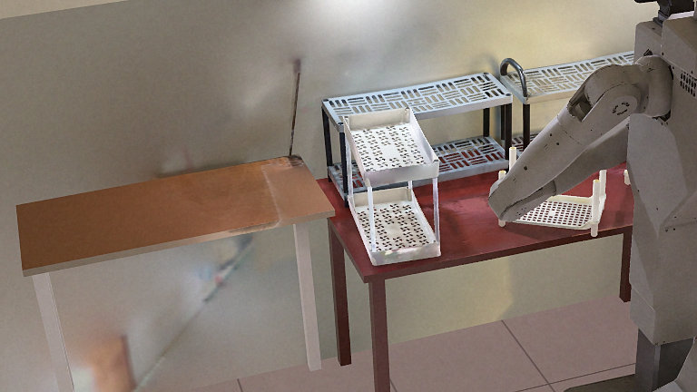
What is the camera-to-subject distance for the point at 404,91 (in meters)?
3.732

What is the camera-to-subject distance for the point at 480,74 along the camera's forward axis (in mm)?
3792

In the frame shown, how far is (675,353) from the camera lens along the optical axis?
328.8 cm

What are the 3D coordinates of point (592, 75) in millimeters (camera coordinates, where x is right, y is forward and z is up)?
(610, 2893, 301)

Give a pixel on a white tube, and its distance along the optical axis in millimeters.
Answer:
(596, 186), 3323 millimeters

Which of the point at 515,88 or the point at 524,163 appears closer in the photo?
the point at 524,163

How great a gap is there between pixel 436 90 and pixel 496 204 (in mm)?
720

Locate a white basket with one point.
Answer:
[573,200]

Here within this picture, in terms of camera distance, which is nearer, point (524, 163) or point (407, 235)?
point (524, 163)

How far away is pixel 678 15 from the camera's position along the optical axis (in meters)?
2.796

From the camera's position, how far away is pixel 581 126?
290.2 cm

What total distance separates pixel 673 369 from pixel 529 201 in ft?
2.262

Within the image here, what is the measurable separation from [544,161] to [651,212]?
1.146ft

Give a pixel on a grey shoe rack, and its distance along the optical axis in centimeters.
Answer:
(471,142), 387.6 centimeters

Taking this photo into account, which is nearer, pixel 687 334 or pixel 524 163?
pixel 524 163

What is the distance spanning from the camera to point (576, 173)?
3160 millimetres

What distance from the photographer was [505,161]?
12.256ft

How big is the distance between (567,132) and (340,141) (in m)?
0.845

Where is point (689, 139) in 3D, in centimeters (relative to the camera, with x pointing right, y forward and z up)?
(83.0, 281.5, 13.8)

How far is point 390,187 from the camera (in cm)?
365.8
